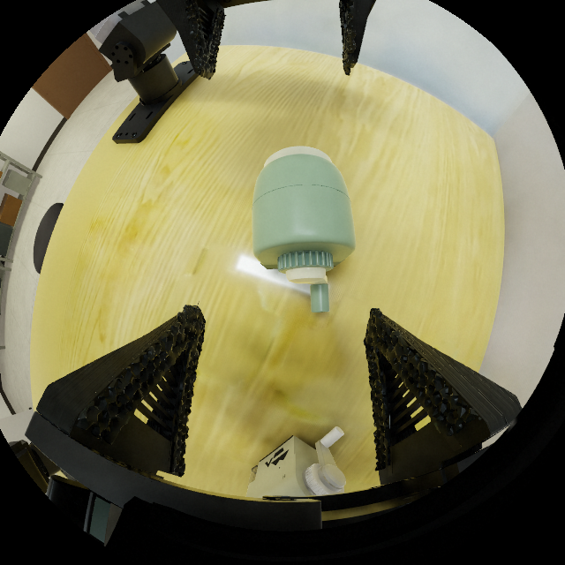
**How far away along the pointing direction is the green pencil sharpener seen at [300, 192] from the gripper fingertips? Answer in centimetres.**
3.6

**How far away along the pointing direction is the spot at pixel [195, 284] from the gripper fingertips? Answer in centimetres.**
7.1

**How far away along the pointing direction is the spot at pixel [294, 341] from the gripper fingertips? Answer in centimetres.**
4.0

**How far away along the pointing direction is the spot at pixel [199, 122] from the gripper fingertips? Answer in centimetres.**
20.1

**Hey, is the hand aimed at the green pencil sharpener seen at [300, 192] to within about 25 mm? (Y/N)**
N

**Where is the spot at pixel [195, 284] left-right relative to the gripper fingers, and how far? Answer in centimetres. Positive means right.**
-7.8

